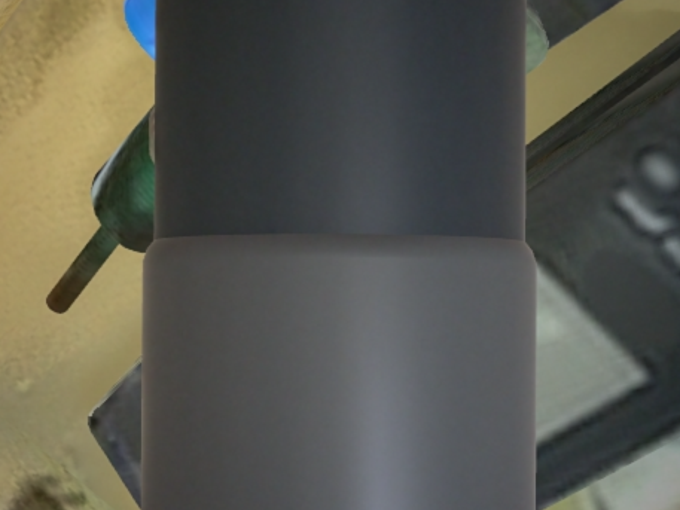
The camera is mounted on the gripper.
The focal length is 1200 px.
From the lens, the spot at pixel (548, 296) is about 0.195 metres away.
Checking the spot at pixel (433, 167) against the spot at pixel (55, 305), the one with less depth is the spot at pixel (433, 167).
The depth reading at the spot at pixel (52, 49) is 0.234 metres.
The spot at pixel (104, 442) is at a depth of 0.217 metres.
